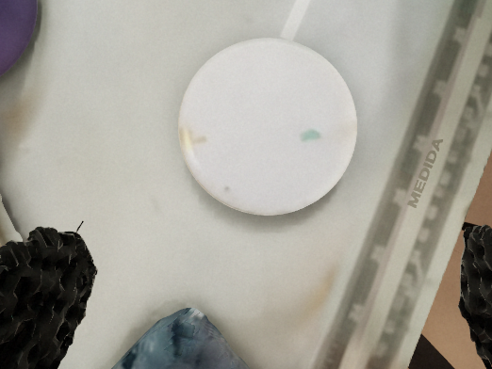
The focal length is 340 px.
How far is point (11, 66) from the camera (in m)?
0.144
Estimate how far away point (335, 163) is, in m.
0.127
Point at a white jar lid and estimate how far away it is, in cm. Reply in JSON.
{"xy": [263, 108], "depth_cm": 12.8}
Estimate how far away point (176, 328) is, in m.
0.129
